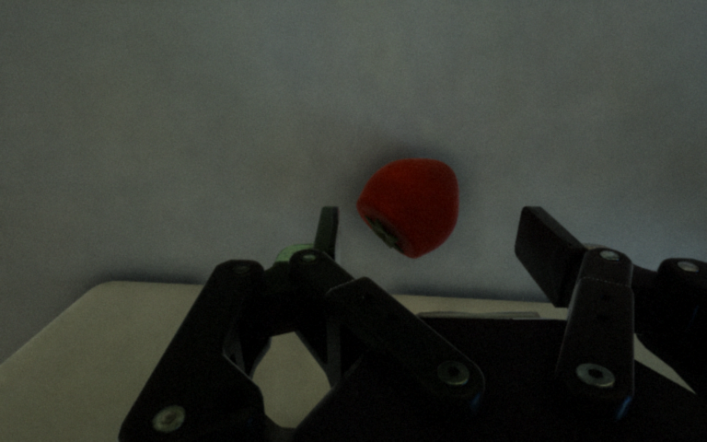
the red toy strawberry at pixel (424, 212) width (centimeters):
4.5
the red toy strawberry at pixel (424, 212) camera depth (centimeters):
16.8
